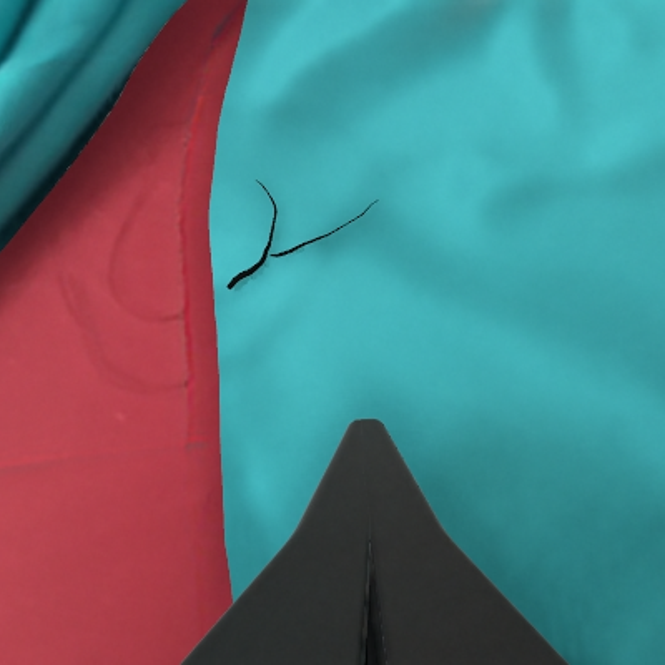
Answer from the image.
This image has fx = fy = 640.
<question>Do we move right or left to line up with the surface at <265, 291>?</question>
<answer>left</answer>
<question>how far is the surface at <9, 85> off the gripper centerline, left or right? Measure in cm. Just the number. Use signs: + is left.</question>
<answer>+7.2</answer>
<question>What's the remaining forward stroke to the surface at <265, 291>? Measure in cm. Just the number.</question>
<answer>3.6</answer>
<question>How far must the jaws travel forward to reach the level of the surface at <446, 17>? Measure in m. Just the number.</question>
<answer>0.088</answer>
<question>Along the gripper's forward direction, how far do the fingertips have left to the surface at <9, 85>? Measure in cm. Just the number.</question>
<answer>6.2</answer>
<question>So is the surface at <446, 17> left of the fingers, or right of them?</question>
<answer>right</answer>
